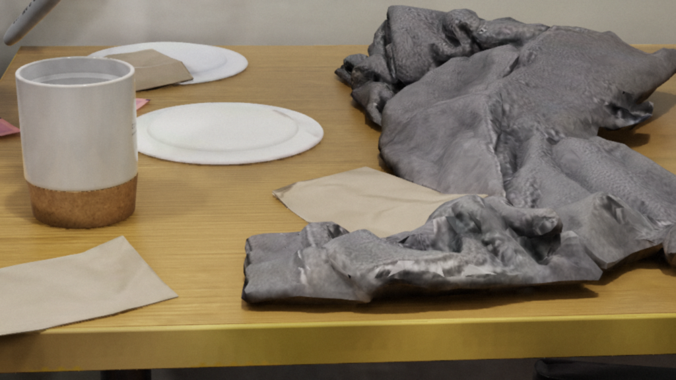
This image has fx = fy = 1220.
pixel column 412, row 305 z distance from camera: 82 cm
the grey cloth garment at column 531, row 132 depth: 104 cm
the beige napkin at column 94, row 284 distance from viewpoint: 83 cm
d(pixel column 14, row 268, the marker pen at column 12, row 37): 24 cm
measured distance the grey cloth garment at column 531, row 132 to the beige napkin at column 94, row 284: 40 cm
